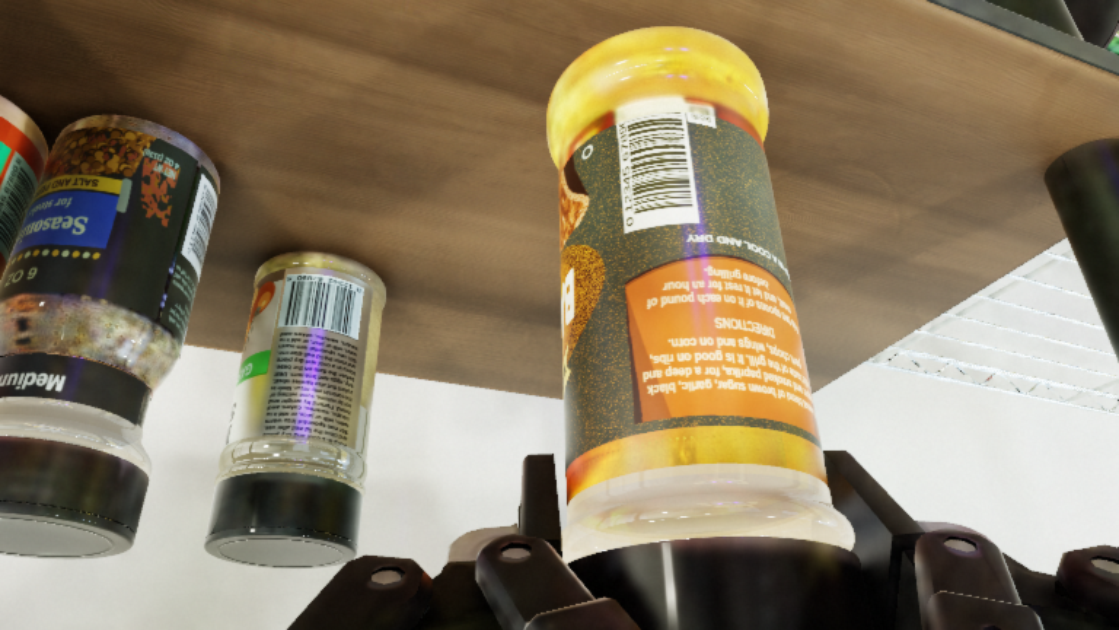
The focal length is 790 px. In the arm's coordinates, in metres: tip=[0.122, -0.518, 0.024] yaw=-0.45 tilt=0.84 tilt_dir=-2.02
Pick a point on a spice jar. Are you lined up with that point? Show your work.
Spice jar: at (684, 133)
Going straight down, the gripper lands at: (648, 148)
Gap right in the picture ≈ 0.001 m
Gap up in the picture ≈ 0.039 m
Picture right, in the arm's axes = (cos(yaw), sin(yaw)) = (cos(-0.45), sin(-0.45)) = (0.900, -0.435)
Picture up, in the arm's axes = (-sin(yaw), cos(yaw)) = (0.435, 0.900)
Move = gap right × picture right + gap up × picture up = 0.001 × (0.900, -0.435) + 0.039 × (0.435, 0.900) = (0.018, 0.035) m
Target = tip + move = (0.122, -0.518) + (0.018, 0.035) = (0.140, -0.483) m
Distance to move = √(0.018² + 0.035²) = 0.039 m
Lined up (within 0.02 m)? 0.039 ≥ 0.02, so no
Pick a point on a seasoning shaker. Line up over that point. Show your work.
Seasoning shaker: at (312, 371)
Going straight down, the gripper lands at: (648, 148)
Gap right in the picture ≈ -0.117 m
Gap up in the picture ≈ -0.109 m
Picture right, in the arm's axes = (cos(yaw), sin(yaw)) = (cos(-0.45), sin(-0.45)) = (0.900, -0.435)
Picture up, in the arm's axes = (-sin(yaw), cos(yaw)) = (0.435, 0.900)
Move = gap right × picture right + gap up × picture up = -0.117 × (0.900, -0.435) + (-0.109) × (0.435, 0.900) = (-0.153, -0.047) m
Target = tip + move = (0.122, -0.518) + (-0.153, -0.047) = (-0.031, -0.565) m
Distance to move = √((-0.153)² + (-0.047)²) = 0.160 m
Lined up to begin with (within 0.02 m)? 0.160 ≥ 0.02, so no
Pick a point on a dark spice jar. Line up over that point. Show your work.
Dark spice jar: at (120, 312)
Going straight down, the gripper lands at: (648, 148)
Gap right in the picture ≈ -0.151 m
Gap up in the picture ≈ -0.035 m
Picture right, in the arm's axes = (cos(yaw), sin(yaw)) = (cos(-0.45), sin(-0.45)) = (0.900, -0.435)
Picture up, in the arm's axes = (-sin(yaw), cos(yaw)) = (0.435, 0.900)
Move = gap right × picture right + gap up × picture up = -0.151 × (0.900, -0.435) + (-0.035) × (0.435, 0.900) = (-0.151, 0.034) m
Target = tip + move = (0.122, -0.518) + (-0.151, 0.034) = (-0.029, -0.484) m
Distance to move = √((-0.151)² + 0.034²) = 0.155 m
Lined up to begin with (within 0.02 m)? 0.155 ≥ 0.02, so no
